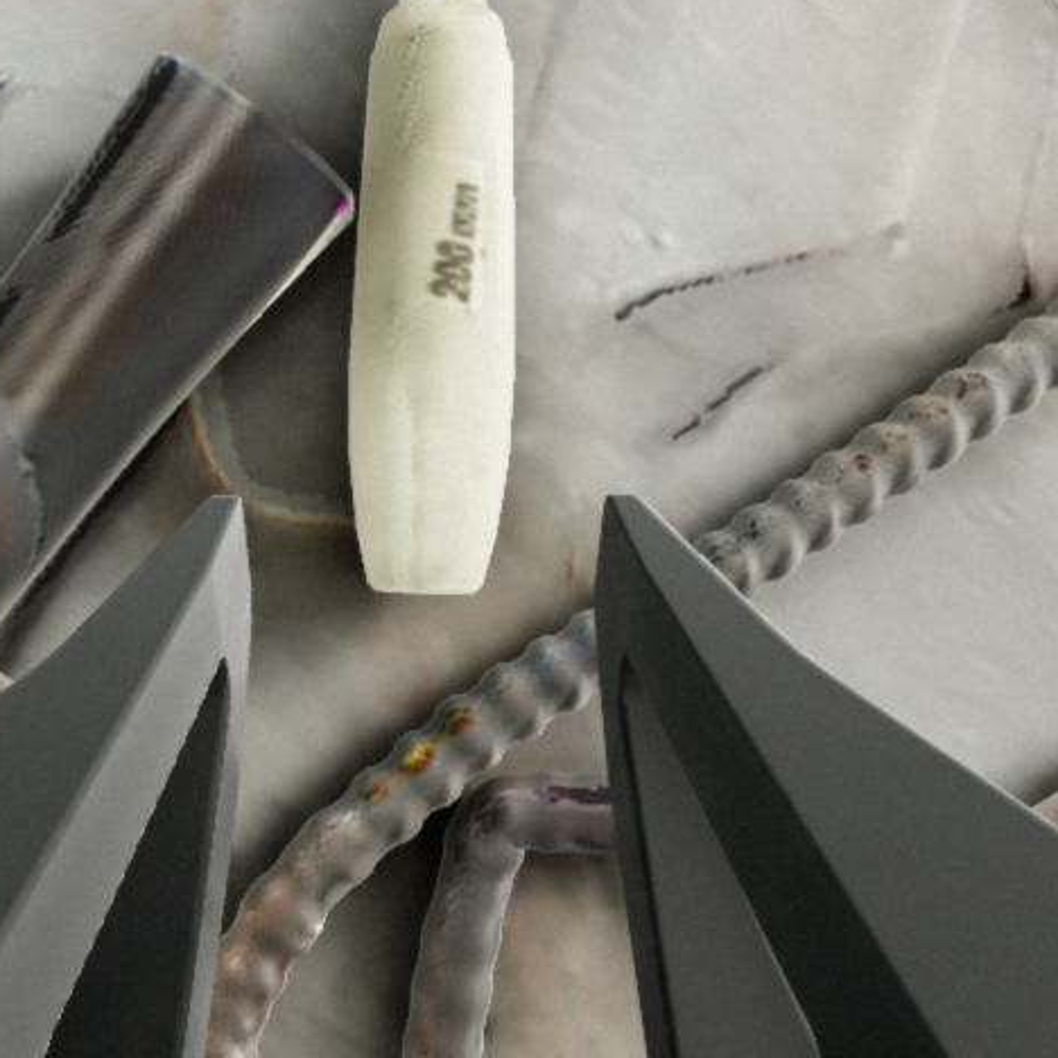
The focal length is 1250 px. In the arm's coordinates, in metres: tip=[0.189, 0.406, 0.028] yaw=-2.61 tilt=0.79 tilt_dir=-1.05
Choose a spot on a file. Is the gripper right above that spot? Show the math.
File: pixel (417, 191)
Where the gripper would land: (416, 561)
Offset right in the image: about 0.001 m
Offset up in the image: about 0.048 m
Image right, in the arm's axes = (cos(yaw), sin(yaw)) = (cos(-2.61), sin(-2.61)) = (-0.862, -0.507)
Image up, in the arm's axes = (-sin(yaw), cos(yaw)) = (0.507, -0.862)
Move = offset right * image right + offset up * image up = 0.001 * (-0.862, -0.507) + 0.048 * (0.507, -0.862) = (0.023, -0.042) m
New position = tip + move = (0.189, 0.406) + (0.023, -0.042) = (0.212, 0.364) m
Distance to move = sqrt(0.023^2 + (-0.042)^2) = 0.048 m
Lined up (within 0.02 m)? 0.048 >= 0.02, so no
